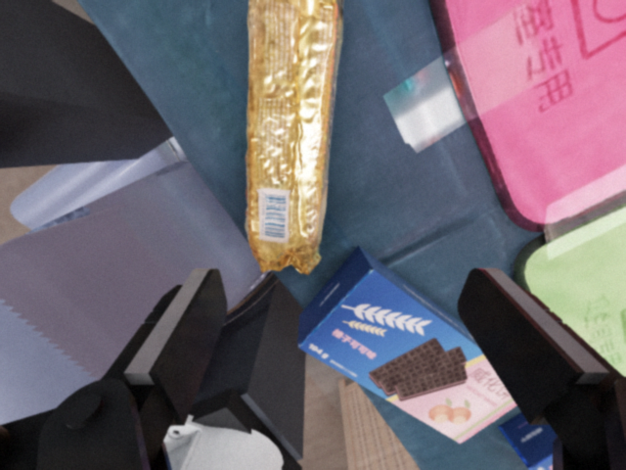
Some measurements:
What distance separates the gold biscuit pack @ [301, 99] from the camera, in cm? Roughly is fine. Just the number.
14

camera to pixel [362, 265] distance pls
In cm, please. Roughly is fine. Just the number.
20

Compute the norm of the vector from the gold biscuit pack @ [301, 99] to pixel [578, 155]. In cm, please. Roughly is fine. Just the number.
23

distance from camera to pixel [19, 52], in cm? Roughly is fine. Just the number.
23

